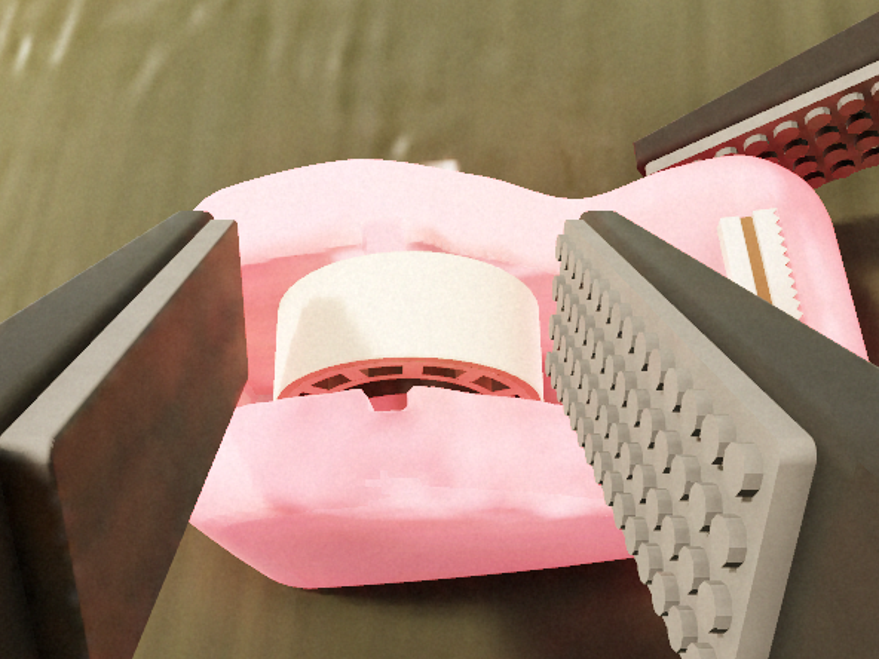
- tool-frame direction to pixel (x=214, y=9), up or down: Up
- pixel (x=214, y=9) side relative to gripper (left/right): Left
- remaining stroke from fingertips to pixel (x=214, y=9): 0.12 meters
